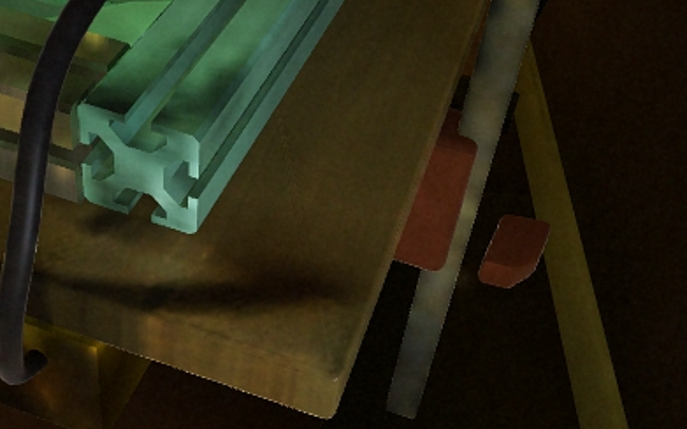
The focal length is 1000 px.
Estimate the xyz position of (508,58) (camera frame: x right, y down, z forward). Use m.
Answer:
(0.059, -0.055, 0.361)

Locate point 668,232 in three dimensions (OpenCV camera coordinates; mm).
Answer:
(332, 19, 1040)

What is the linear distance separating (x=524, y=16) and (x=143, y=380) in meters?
0.786

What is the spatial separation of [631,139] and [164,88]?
94.5cm

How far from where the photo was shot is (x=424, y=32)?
1.316ft

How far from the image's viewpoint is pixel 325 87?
14.41 inches

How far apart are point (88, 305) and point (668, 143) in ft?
2.916

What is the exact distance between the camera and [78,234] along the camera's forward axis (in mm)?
296

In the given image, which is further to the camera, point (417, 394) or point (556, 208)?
point (556, 208)

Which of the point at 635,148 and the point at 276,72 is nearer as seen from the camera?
the point at 276,72

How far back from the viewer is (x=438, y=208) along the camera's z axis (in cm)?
40.2

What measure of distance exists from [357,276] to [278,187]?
0.045m

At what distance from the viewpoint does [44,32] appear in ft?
0.994

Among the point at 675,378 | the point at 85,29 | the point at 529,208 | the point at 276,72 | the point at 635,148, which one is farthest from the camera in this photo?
the point at 529,208

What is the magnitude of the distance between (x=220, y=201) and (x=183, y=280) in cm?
3.6

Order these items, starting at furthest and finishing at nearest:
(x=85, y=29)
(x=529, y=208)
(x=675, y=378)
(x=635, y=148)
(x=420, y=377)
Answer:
(x=529, y=208)
(x=635, y=148)
(x=675, y=378)
(x=420, y=377)
(x=85, y=29)

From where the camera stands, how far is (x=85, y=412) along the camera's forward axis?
0.313m

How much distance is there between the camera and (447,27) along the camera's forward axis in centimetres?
40.6

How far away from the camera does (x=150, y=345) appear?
285 mm

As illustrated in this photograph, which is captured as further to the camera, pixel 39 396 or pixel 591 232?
pixel 591 232

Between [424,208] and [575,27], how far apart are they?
3.577ft

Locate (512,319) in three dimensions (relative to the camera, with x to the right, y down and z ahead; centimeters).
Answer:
(22.1, 13.7, 132.2)

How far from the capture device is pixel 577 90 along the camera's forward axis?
138.6 cm
